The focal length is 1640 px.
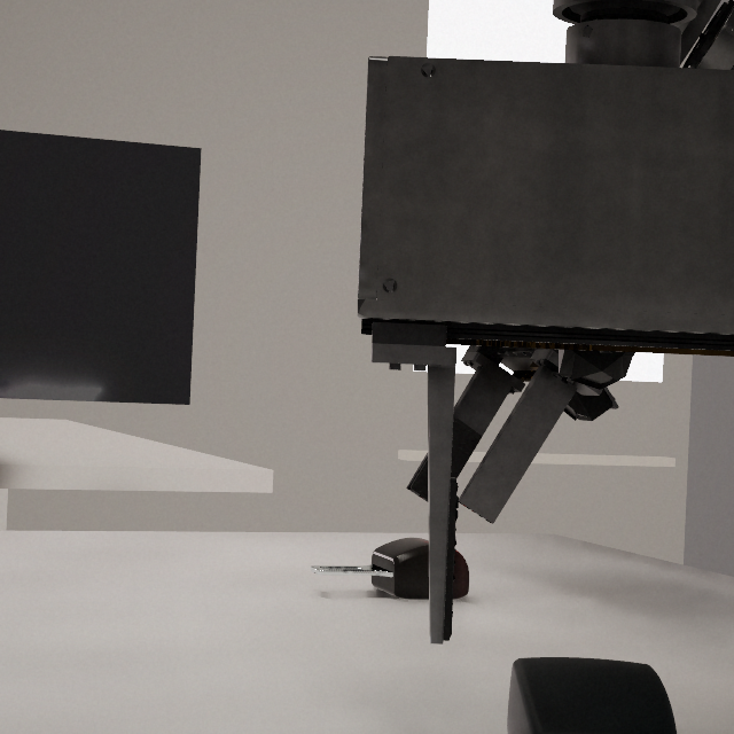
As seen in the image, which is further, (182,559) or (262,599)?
(182,559)

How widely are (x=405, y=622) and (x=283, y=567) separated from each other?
0.723ft

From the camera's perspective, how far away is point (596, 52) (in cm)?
51.9

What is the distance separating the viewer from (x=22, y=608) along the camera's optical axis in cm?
83.3

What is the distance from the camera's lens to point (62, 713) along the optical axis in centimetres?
59.2

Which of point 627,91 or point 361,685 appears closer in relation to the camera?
point 627,91

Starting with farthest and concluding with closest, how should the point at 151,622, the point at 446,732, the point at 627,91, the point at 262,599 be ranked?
the point at 262,599 → the point at 151,622 → the point at 446,732 → the point at 627,91

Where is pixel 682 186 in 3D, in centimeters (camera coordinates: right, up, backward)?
(9.9, 5.7, -51.2)

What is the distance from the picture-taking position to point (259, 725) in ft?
1.93

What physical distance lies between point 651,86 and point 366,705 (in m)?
0.26

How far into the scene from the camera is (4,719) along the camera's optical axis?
579mm

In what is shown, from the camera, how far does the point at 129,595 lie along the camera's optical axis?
89.4 centimetres

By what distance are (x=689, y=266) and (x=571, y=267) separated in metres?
0.04

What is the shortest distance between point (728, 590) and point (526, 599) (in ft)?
0.53

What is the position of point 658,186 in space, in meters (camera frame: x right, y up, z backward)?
(0.091, 0.057, -0.512)

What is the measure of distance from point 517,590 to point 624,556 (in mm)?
235

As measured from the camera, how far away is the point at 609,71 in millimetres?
513

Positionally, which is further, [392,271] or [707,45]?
[707,45]

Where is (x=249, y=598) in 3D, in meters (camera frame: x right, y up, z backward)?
(-0.065, -0.128, -0.906)

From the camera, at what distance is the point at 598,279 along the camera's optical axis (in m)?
0.51

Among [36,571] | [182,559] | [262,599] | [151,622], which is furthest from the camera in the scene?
[182,559]

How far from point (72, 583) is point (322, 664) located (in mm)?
266

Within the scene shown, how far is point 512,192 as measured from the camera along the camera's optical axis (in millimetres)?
513
